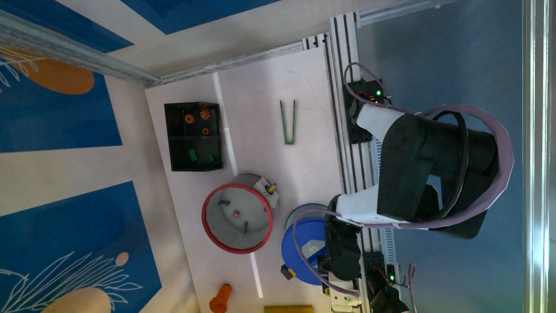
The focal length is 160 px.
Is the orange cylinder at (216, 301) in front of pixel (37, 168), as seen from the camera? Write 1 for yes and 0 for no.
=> 0
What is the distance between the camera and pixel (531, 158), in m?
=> 0.506
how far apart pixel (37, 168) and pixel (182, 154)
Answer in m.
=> 0.320
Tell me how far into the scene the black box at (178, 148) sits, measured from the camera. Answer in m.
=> 0.618
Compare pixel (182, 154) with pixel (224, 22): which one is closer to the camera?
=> pixel (224, 22)
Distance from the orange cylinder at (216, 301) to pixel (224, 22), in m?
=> 0.984
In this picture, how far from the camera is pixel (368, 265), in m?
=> 0.600
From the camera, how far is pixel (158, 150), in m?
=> 0.687
